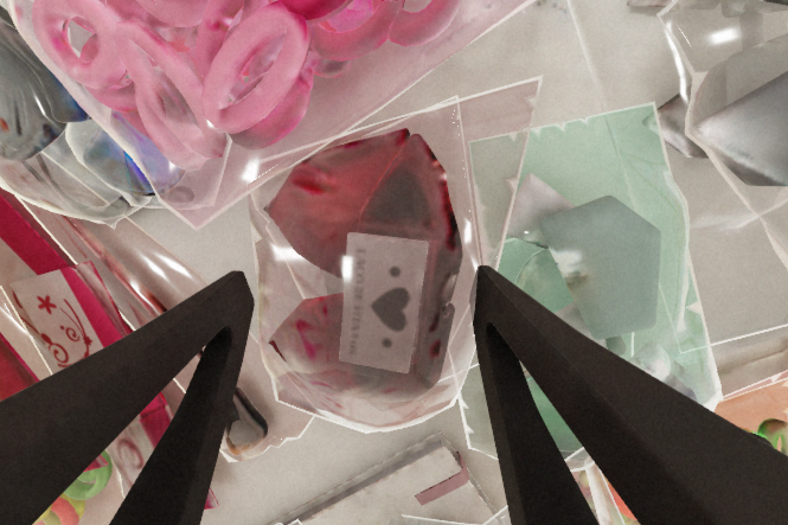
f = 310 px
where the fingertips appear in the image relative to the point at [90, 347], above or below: Above.
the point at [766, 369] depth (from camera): 150 millimeters.
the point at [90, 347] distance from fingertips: 126 millimeters.
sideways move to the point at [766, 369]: Right: 192 millimeters.
